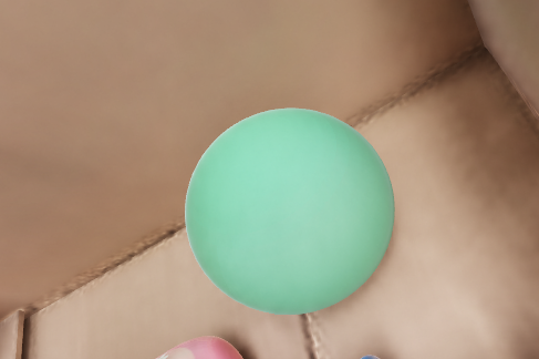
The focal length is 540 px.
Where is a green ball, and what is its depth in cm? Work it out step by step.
Position in the image: (279, 214)
Edges: (185, 211), (395, 211)
Apparent span = 395 - 185 = 210 px
True span ~ 5.8 cm
Distance = focal length * true span / apparent span = 540 * 5.8 / 210 = 14.9 cm
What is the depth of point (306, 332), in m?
0.185
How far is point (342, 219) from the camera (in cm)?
13.7
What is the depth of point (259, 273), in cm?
14.3
